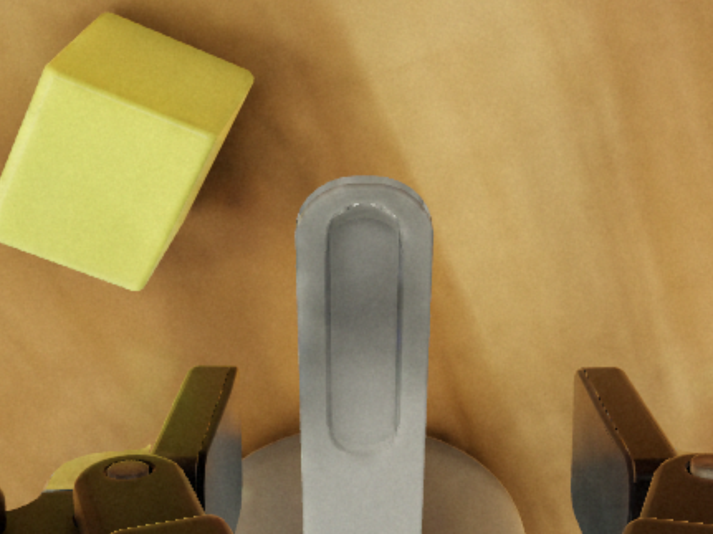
Query: Assess if point (12, 410) is at a larger distance from the camera than point (454, 53). Yes or no?
Result: yes
Query: Find the distance between point (568, 68) and the camera. Tell me briefly.
Result: It's roughly 22.4 cm from the lens.
Query: Please compute the straight-line distance between point (500, 113) and point (265, 415). Tell me briefly.
Result: Estimated: 8.6 cm.
Query: For this image, determine the depth of point (485, 40). Tell me briefly.
Result: The camera is 22.0 cm from point (485, 40).
